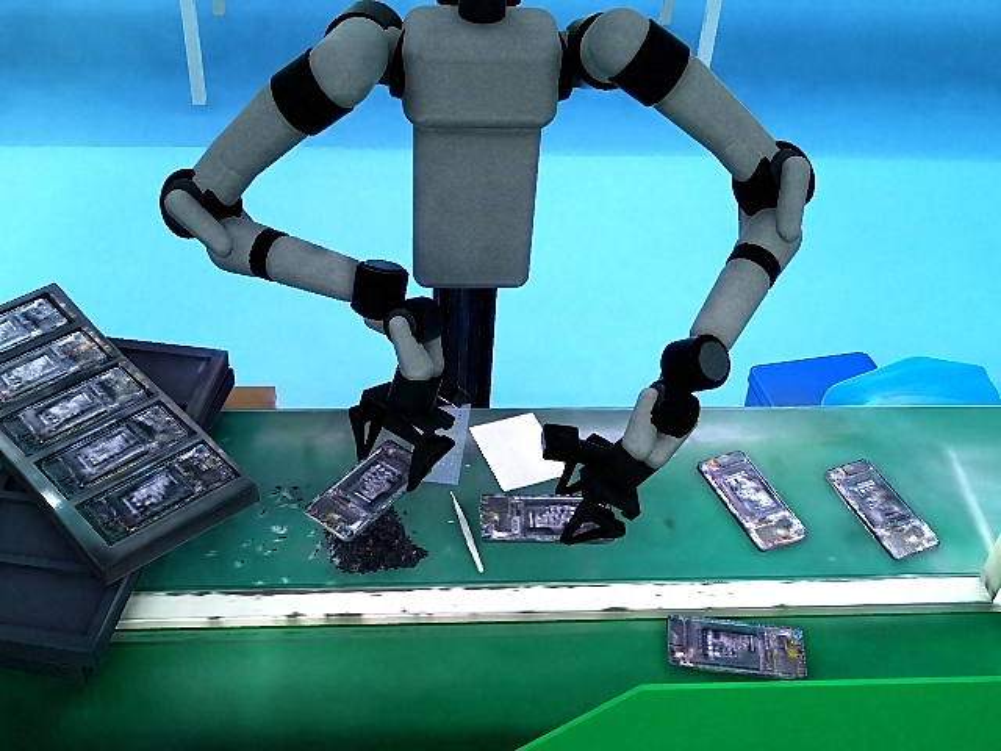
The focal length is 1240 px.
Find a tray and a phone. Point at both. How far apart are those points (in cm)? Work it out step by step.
Tray: pixel (13, 454), depth ~ 152.0 cm
Phone: pixel (526, 518), depth ~ 152.5 cm
Difference across the image ~ 63.4 cm
Depth difference = 152.5 - 152.0 = 0.5 cm
Straight-line distance = sqrt(difference across the image**2 + depth difference**2) = sqrt(63.4**2 + 0.5**2) = 63.4 cm
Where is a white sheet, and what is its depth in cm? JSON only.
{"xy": [507, 449], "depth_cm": 170.1}
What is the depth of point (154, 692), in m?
1.408
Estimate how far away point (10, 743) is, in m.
1.350
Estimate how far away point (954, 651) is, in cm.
151.0
